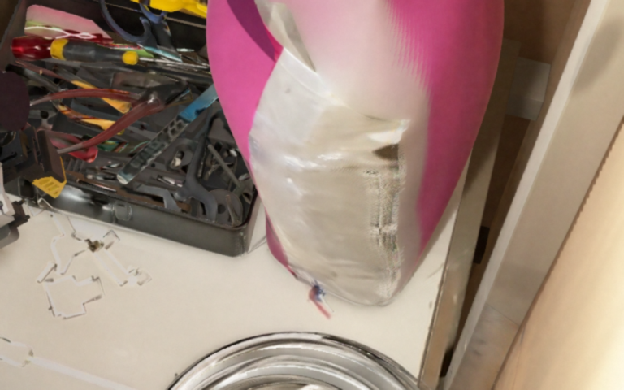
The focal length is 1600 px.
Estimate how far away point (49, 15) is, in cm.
202.6
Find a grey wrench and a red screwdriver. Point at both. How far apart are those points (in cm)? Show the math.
Grey wrench: at (194, 170), depth ≈ 193.6 cm
Red screwdriver: at (36, 48), depth ≈ 199.6 cm
Offset across the image ≈ 25.3 cm
Depth offset = 199.6 - 193.6 = 6.0 cm
Distance = √(offset across the image² + depth offset²) = √(25.3² + 6.0²) = 26.0 cm
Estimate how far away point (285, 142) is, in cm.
160.4
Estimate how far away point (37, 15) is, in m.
2.025
